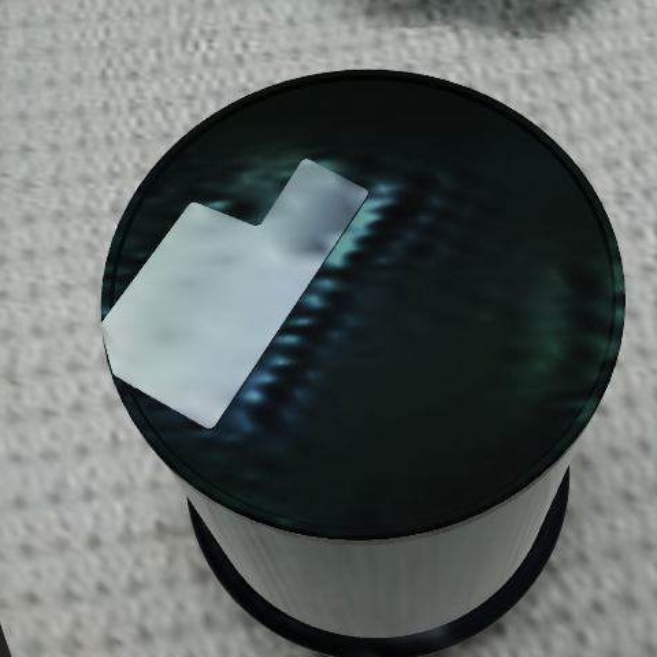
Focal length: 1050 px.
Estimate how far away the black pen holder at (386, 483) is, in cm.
16.0
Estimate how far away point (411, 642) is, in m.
0.228
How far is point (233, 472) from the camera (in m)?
0.150
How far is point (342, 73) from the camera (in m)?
0.178
